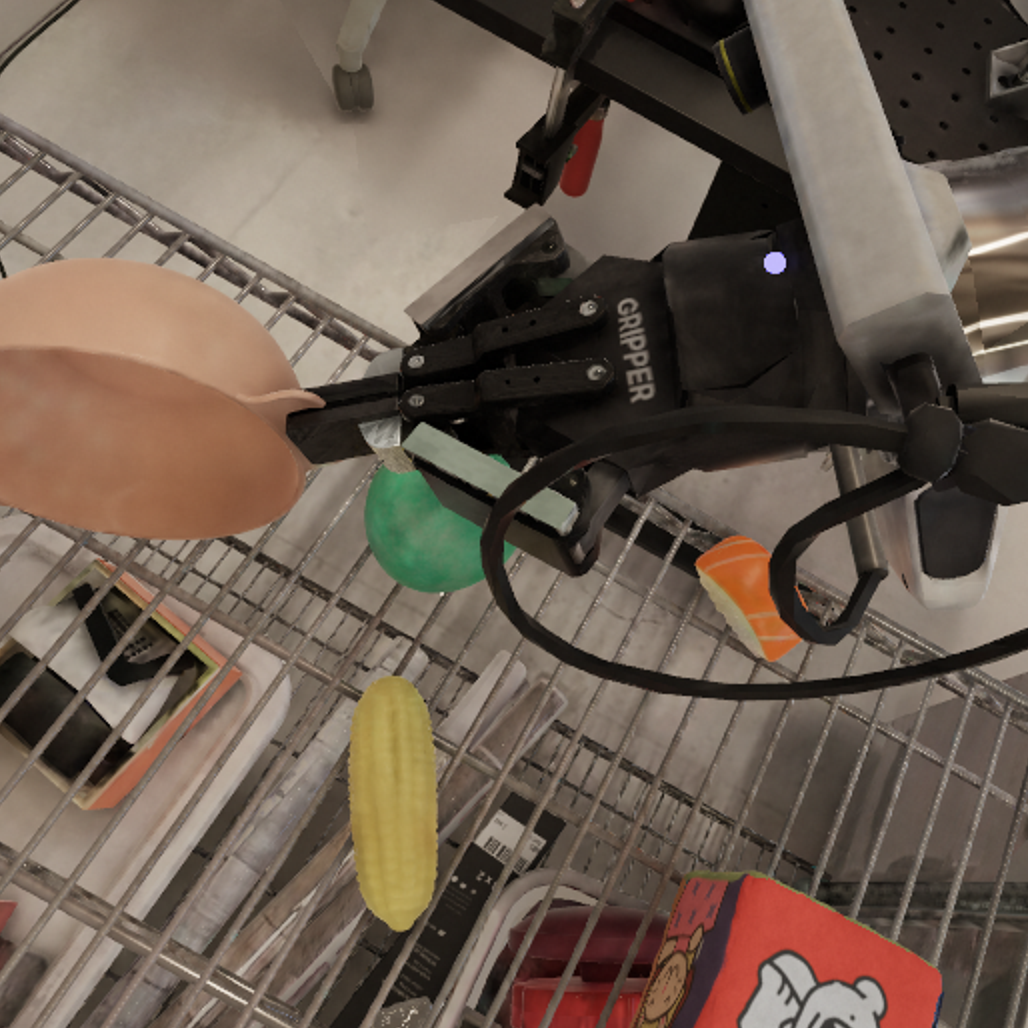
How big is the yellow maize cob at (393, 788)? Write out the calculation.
Real size ≈ 9.2 cm
Edges: (393, 676), (393, 930)
Apparent size = 930 - 676 = 254 px
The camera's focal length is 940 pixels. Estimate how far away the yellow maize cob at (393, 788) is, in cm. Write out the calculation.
Depth = focal length × real size / apparent size = 940 × 9.2 / 254 = 34.0 cm
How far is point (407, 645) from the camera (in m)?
0.940
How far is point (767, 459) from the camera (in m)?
0.290
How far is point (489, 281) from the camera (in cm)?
31.0
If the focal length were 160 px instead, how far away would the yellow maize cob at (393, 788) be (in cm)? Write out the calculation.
Depth = focal length × real size / apparent size = 160 × 9.2 / 254 = 5.8 cm
